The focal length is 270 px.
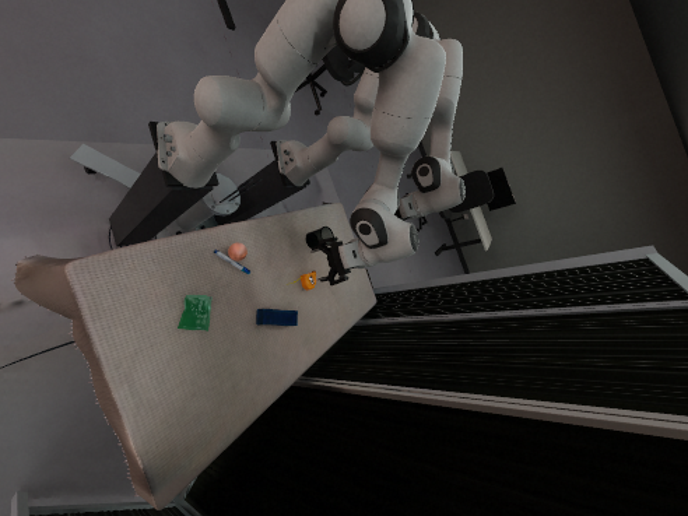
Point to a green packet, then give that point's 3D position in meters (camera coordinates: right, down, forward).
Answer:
(200, 316), at (-0.414, 0.171, 0.728)

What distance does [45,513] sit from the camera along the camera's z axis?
773 millimetres

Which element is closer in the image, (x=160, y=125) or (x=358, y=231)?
(x=358, y=231)

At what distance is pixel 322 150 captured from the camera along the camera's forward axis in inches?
40.17

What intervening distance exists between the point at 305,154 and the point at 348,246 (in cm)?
56.6

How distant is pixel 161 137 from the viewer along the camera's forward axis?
716 millimetres

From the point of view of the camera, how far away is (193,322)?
0.709 meters

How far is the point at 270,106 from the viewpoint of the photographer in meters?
0.577

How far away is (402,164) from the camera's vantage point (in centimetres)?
65.0

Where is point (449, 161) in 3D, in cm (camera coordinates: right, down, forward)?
(34.5, -32.4, 93.5)

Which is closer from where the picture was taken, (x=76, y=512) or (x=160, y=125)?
(x=160, y=125)

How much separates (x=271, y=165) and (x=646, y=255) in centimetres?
160.4

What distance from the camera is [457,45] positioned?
0.760 metres

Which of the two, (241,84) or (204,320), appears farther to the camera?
(204,320)

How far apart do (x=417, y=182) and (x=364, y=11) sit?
562 mm

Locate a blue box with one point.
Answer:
[283,315]

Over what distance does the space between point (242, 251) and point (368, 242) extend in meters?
0.414

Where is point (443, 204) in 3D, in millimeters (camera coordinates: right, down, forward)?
(297, -163, 861)

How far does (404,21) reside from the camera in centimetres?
38.1
